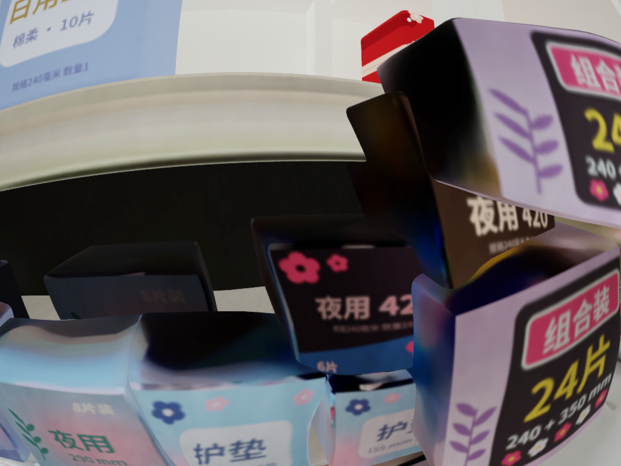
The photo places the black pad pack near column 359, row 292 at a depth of 6 inches.
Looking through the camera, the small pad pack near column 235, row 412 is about 6 inches away.
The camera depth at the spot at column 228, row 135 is 5 inches.
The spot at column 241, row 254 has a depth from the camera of 20 inches.
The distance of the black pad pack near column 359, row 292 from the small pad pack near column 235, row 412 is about 4 inches.
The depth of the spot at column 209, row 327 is 7 inches.
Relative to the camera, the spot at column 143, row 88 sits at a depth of 4 inches.
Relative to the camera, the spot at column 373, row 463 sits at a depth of 7 inches.
